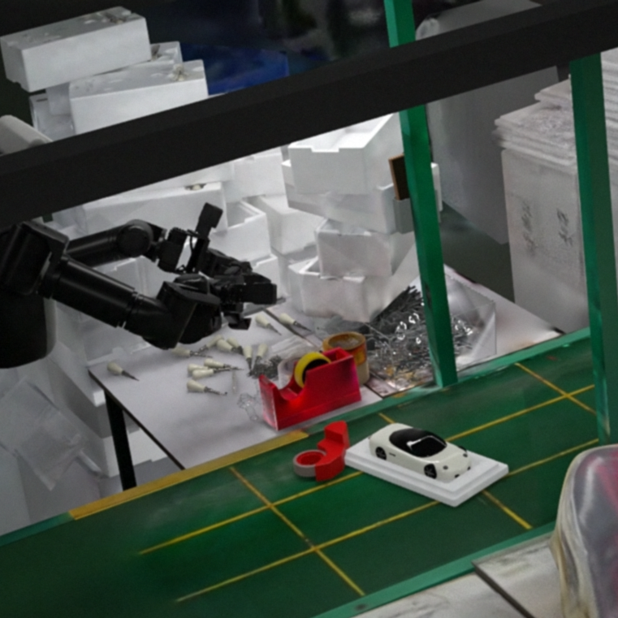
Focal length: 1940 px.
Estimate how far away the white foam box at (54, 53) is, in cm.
475.1
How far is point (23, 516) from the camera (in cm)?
534.7
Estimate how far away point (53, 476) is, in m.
4.653
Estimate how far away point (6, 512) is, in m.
5.316
